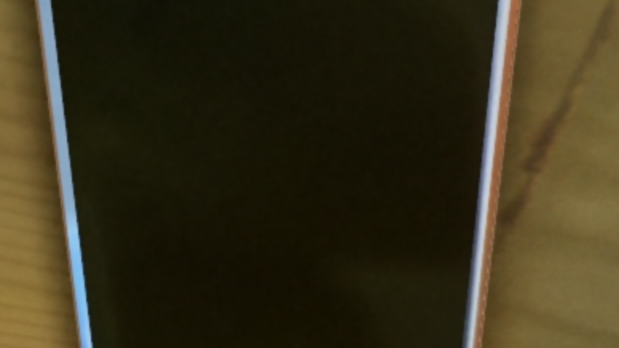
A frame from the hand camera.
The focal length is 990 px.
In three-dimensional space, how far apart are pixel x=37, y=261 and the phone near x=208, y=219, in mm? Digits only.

40

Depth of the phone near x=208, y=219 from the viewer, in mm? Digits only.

182

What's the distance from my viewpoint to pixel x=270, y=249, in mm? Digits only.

185

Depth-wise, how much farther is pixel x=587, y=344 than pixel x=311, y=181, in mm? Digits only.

29

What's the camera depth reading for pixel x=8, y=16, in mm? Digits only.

174

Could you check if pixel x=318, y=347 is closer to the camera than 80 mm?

No

